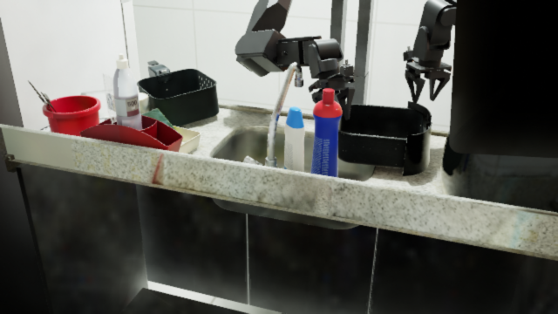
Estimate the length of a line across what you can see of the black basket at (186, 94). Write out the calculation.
Real size ~ 24.5 cm
Edges: (138, 87), (218, 104)
Size in pixels = sqrt((218 - 138)**2 + (104 - 87)**2) = 82 px
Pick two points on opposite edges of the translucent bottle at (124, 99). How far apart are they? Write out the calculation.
Real size ~ 5.5 cm
Edges: (114, 101), (138, 98)
Size in pixels = sqrt((138 - 114)**2 + (101 - 98)**2) = 24 px
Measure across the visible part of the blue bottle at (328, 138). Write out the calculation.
Real size ~ 5.4 cm
Edges: (313, 138), (338, 139)
Size in pixels = sqrt((338 - 313)**2 + (139 - 138)**2) = 25 px
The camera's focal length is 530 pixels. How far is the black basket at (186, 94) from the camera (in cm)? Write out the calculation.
Distance from the camera = focal length * real size / size in pixels = 530 * 24.5 / 82 = 158.4 cm
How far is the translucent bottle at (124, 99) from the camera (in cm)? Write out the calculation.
Distance from the camera = focal length * real size / size in pixels = 530 * 5.5 / 24 = 121.5 cm
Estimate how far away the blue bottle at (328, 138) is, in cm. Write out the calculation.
Distance from the camera = focal length * real size / size in pixels = 530 * 5.4 / 25 = 114.5 cm
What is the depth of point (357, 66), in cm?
187.7
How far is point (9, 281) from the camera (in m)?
1.772
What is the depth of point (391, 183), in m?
1.270
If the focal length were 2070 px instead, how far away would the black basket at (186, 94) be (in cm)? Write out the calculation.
Distance from the camera = focal length * real size / size in pixels = 2070 * 24.5 / 82 = 618.5 cm
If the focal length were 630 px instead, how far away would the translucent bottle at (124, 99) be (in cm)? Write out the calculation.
Distance from the camera = focal length * real size / size in pixels = 630 * 5.5 / 24 = 144.4 cm
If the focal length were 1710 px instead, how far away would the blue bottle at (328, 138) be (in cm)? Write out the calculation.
Distance from the camera = focal length * real size / size in pixels = 1710 * 5.4 / 25 = 369.4 cm
